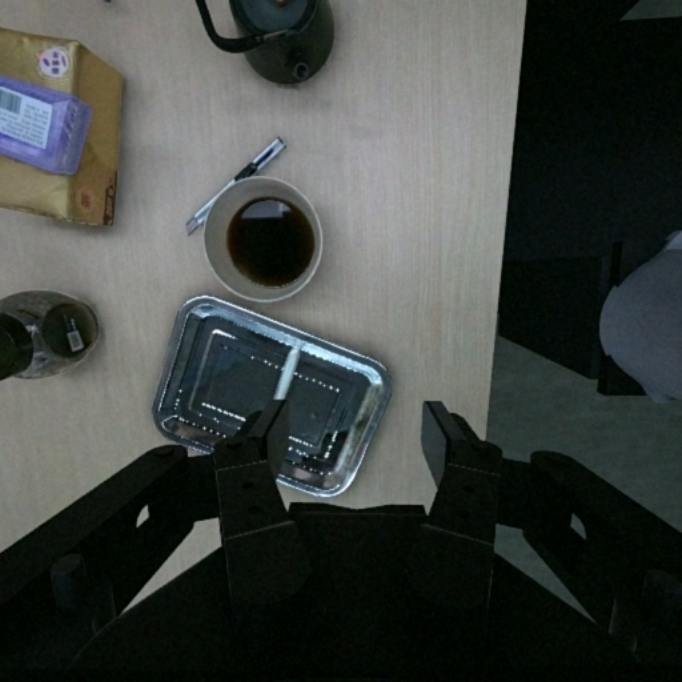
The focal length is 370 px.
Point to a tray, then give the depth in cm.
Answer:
[217,388], 45.4 cm

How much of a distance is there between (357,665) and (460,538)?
24 mm

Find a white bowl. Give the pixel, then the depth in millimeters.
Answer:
[252, 261], 402 millimeters

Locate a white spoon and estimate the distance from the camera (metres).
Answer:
[293,353], 0.436 metres

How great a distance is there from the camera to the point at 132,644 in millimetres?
53

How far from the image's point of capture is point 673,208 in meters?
0.849

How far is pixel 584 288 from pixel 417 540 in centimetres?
47.8

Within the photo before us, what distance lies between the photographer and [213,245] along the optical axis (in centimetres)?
37.8

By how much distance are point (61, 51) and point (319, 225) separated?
0.274 meters

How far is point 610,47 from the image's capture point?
79.5 centimetres

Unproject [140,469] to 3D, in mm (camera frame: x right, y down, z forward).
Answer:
(-52, 34, 96)

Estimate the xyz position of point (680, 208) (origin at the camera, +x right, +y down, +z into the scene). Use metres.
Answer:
(0.781, -0.305, 0.849)

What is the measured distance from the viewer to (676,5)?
0.941 metres

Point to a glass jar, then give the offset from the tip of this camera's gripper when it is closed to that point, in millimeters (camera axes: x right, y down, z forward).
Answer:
(75, 323), offset (-307, -55, 266)

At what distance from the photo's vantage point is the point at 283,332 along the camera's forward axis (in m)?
0.421

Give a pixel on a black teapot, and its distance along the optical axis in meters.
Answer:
(296, 51), 0.340 meters

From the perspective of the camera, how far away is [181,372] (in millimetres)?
448

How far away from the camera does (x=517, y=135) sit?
838 millimetres

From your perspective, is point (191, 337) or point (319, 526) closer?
point (319, 526)

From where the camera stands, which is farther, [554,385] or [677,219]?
[554,385]

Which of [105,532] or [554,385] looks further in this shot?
[554,385]

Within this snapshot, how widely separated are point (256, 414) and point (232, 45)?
316mm
